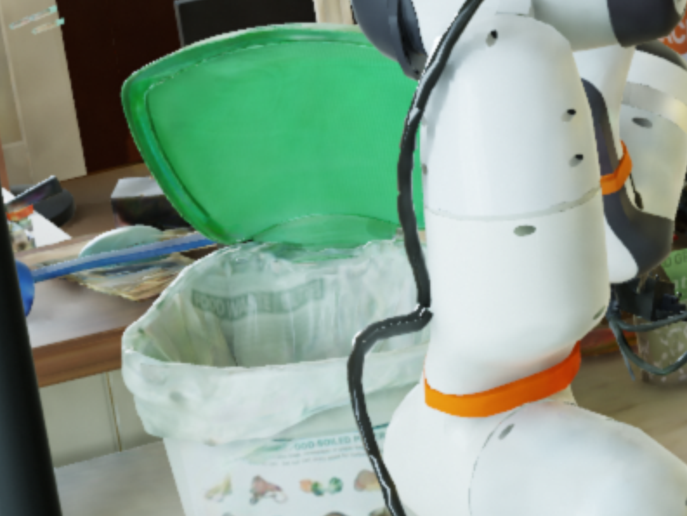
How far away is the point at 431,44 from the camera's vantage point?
198.4 centimetres

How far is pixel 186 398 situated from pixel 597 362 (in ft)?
1.890

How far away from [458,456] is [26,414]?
1.611 feet

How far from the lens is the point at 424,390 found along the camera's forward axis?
2.025m

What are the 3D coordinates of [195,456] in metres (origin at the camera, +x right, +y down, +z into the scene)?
(-0.117, 0.156, 2.544)

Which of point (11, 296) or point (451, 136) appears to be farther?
point (451, 136)

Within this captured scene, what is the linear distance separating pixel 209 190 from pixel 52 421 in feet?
1.203

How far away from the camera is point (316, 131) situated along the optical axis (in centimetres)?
261.9

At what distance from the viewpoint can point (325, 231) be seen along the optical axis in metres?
2.655

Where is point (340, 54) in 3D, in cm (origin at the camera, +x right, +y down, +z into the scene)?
(-0.2, -16.2, 256.5)

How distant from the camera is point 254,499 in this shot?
253.7cm

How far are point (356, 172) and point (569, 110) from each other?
0.690 m

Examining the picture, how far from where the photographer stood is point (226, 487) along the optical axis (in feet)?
8.339

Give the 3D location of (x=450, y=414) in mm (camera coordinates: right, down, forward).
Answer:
(67, 98, 2016)

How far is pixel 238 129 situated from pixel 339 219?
113 millimetres

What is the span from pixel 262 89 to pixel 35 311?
1.159 ft

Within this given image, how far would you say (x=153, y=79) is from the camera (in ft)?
8.528

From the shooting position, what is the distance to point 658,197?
233.6 cm

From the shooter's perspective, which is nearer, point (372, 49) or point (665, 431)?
point (372, 49)

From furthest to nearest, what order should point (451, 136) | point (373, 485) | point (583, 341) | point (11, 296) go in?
point (583, 341), point (373, 485), point (451, 136), point (11, 296)

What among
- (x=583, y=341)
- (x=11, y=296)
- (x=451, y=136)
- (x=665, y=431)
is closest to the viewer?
(x=11, y=296)

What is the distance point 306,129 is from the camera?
2619 mm

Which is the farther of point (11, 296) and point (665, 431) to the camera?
point (665, 431)
